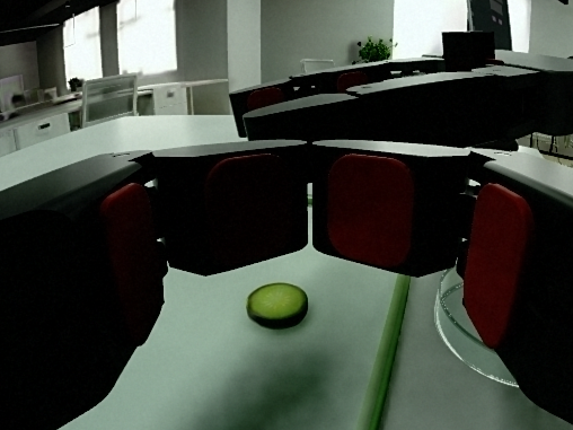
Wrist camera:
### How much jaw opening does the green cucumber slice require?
3.2 cm

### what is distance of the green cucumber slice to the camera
18.2 cm

